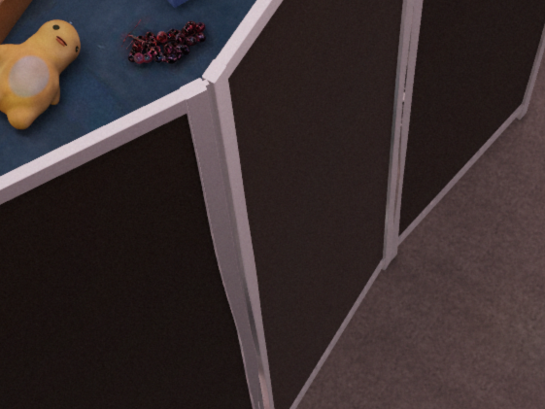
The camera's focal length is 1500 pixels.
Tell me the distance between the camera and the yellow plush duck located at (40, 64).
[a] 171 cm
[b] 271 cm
[b]
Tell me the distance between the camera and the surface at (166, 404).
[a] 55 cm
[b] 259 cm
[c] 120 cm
[b]
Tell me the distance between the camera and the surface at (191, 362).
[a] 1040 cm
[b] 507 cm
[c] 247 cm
[c]
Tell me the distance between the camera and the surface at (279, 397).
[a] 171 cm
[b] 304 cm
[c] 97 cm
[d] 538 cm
[b]
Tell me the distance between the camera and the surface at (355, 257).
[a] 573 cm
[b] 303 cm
[b]
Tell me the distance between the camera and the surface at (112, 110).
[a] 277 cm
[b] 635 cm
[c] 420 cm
[a]
